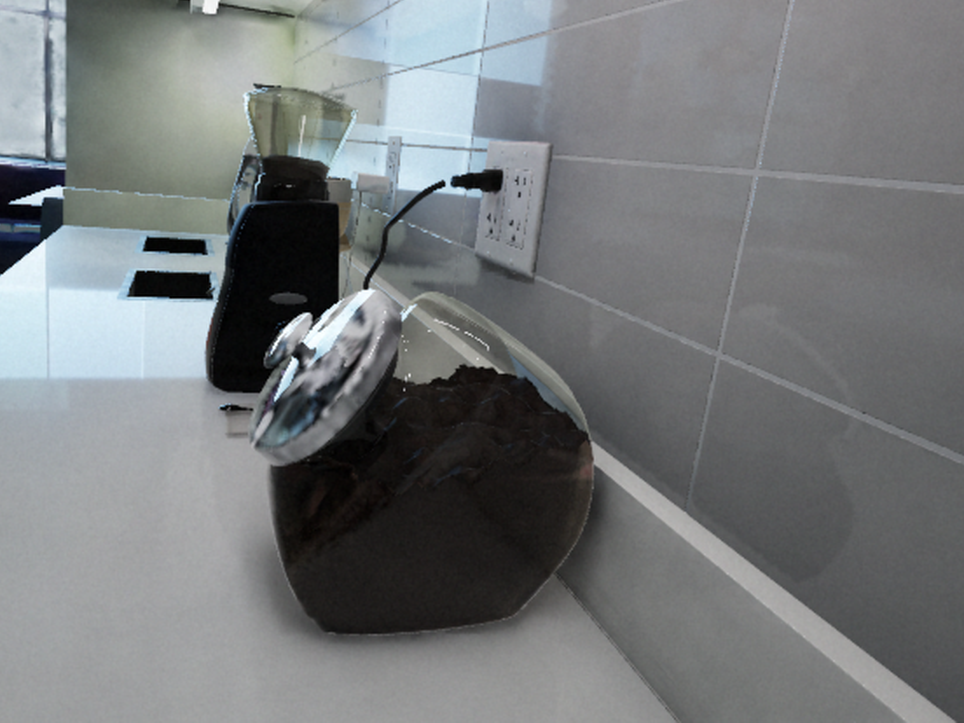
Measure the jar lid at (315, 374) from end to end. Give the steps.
Actual span ≈ 12.7 cm
Endpoints: (251, 447), (385, 296)
Span in the image = √((385 − 251)² + (447 − 296)²) = 202 px
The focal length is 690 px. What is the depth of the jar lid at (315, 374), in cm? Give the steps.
Distance from the camera = focal length × actual span ÷ span in the image = 690 × 12.7 ÷ 202 = 43.4 cm
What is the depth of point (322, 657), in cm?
41.4
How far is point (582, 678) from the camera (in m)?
0.419
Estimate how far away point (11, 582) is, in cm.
45.1
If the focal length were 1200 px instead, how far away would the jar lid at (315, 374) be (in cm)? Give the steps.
Distance from the camera = focal length × actual span ÷ span in the image = 1200 × 12.7 ÷ 202 = 75.4 cm
